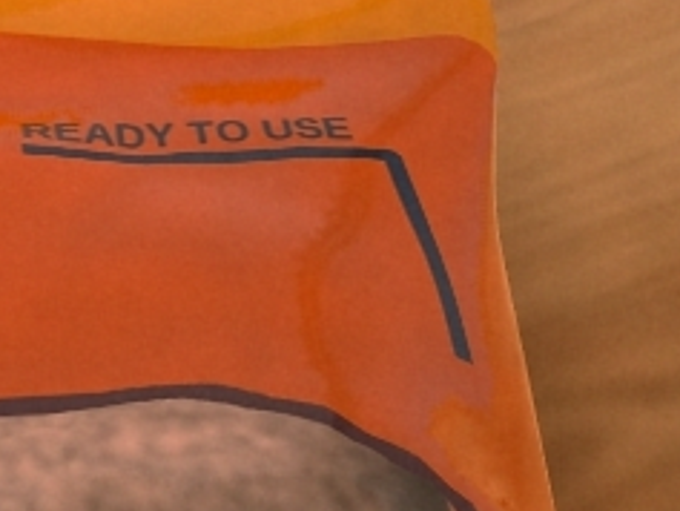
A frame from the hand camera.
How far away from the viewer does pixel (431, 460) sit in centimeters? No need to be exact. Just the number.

11

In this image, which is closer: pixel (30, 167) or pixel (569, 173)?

pixel (30, 167)

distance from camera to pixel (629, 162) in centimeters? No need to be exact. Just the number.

18

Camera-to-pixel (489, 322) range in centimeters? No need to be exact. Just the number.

13

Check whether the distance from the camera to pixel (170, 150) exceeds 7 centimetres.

Yes

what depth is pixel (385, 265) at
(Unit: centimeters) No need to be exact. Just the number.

12

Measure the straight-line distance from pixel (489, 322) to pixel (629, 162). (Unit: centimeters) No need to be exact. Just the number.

6

